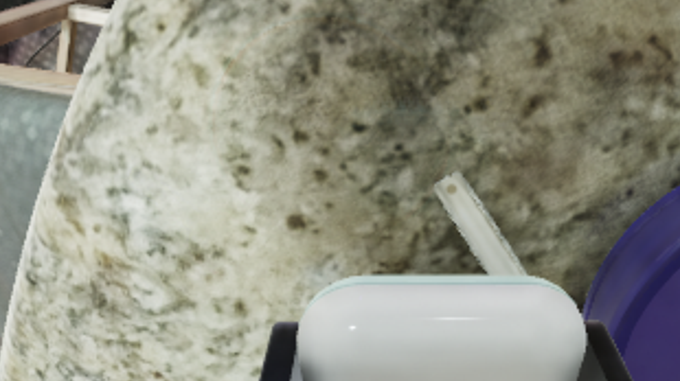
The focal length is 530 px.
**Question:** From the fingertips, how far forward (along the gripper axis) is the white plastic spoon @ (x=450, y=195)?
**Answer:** ~49 mm

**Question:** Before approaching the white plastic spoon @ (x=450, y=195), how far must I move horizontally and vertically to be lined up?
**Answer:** 7 mm to the right, 15 mm up

